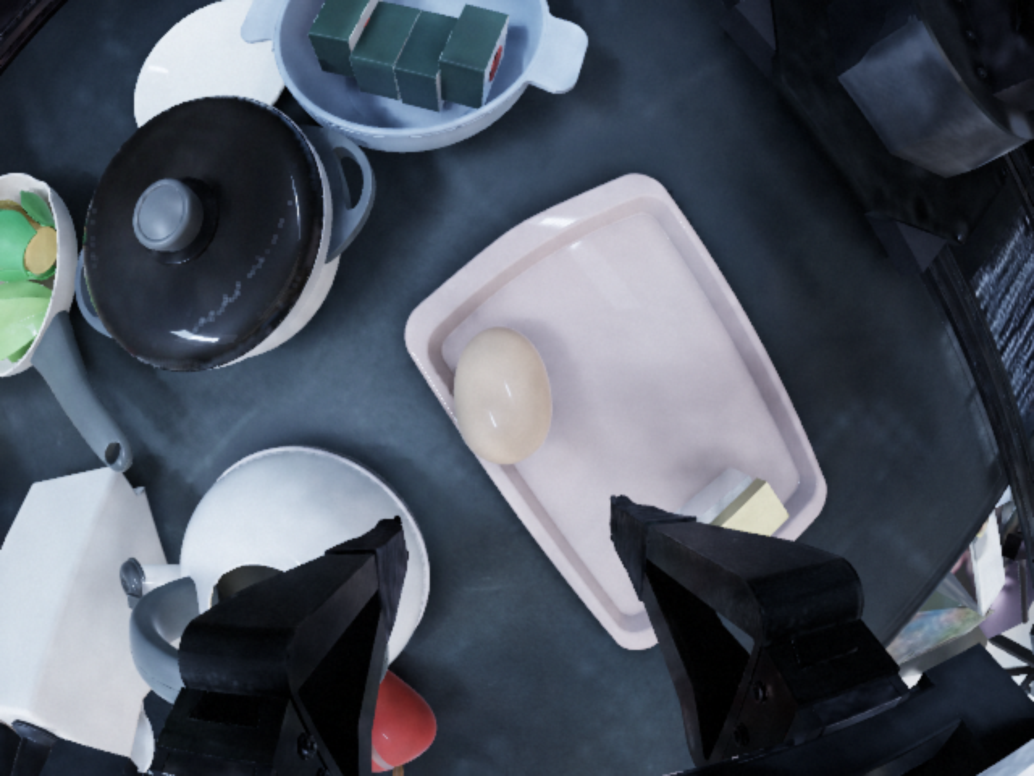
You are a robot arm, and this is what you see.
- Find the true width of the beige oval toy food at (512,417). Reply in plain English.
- Something like 4.0 cm.
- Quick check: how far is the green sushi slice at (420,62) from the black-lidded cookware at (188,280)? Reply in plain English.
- Close to 13.3 cm.
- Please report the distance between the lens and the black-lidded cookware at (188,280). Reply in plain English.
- Depth: 17.0 cm.
